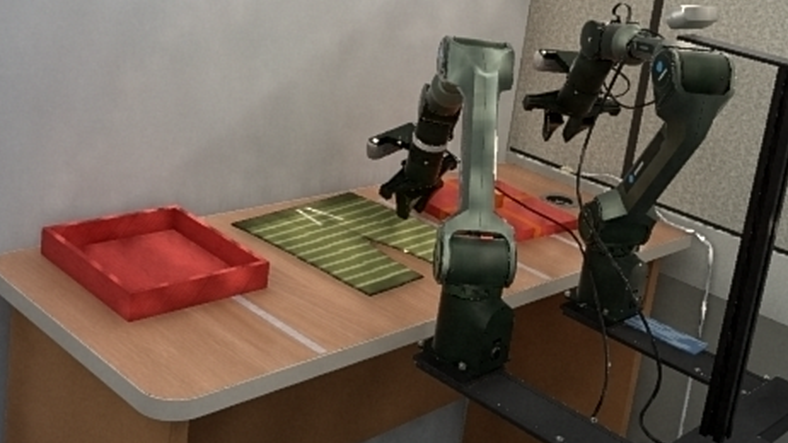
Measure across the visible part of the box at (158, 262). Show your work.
Real size ≈ 22.9 cm
Endpoints: (70, 277), (247, 248)
Apparent size = √((247 - 70)² + (277 - 248)²) = 179 px
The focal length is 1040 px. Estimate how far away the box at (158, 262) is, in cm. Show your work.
Distance = focal length · real size / apparent size = 1040 · 22.9 / 179 = 133.1 cm
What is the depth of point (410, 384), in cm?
203.0
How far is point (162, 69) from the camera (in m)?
1.520
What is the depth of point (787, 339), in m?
1.833
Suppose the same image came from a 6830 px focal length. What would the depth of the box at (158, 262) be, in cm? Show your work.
Distance = focal length · real size / apparent size = 6830 · 22.9 / 179 = 873.8 cm
